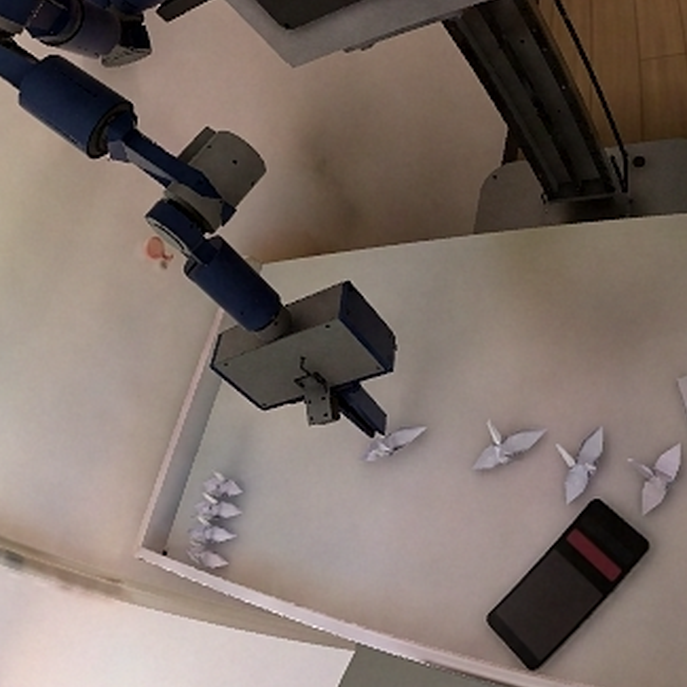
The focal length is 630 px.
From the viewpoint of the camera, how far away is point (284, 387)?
0.600m

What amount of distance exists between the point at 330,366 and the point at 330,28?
0.367 m

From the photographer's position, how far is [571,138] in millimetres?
1050

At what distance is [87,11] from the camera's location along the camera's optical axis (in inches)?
22.65

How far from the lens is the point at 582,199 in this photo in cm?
113.4

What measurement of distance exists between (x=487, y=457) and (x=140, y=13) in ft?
2.346

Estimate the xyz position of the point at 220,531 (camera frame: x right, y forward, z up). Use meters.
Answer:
(-0.156, 0.777, -0.244)

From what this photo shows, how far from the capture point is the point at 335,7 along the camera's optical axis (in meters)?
0.591

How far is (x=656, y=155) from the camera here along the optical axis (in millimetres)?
1126

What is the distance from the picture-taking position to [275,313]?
0.562 m

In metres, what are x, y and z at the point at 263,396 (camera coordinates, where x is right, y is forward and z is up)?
(-0.079, 0.615, -0.052)

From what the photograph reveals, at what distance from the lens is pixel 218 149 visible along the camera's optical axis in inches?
18.61

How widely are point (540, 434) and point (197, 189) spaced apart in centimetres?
39.5

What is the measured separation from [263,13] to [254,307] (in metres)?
0.349

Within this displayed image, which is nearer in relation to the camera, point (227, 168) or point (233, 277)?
point (227, 168)

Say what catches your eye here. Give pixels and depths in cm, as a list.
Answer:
- black phone [618,550]: 49.8 cm
